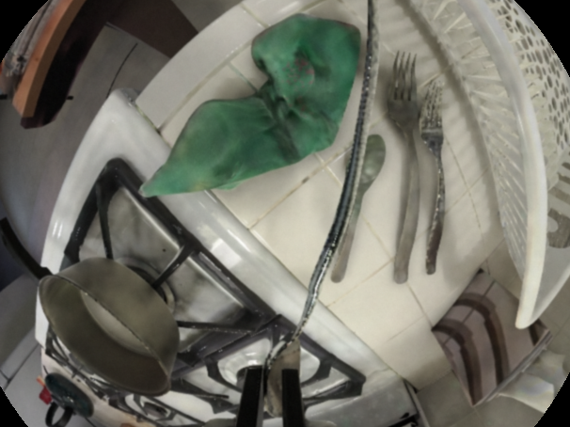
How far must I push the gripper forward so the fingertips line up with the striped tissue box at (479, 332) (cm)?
about 6.6 cm
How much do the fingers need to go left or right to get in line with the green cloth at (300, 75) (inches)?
0.7 in right
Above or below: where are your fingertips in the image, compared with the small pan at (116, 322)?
below
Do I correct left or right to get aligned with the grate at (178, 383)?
left
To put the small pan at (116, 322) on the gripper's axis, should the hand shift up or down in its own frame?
down
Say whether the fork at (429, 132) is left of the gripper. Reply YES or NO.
NO
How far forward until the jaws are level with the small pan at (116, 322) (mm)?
about 104 mm
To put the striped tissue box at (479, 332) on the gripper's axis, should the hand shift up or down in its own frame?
down
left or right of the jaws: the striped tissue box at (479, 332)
right
